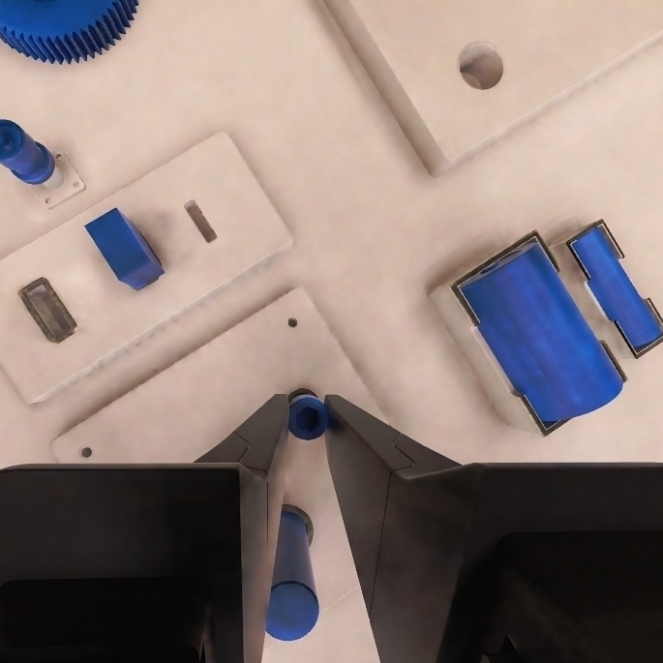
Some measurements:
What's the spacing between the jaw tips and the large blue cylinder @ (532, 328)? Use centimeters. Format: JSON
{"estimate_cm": 8.1}
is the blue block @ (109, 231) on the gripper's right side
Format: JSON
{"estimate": false}
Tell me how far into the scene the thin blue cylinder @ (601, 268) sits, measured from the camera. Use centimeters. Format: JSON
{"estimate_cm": 13.6}
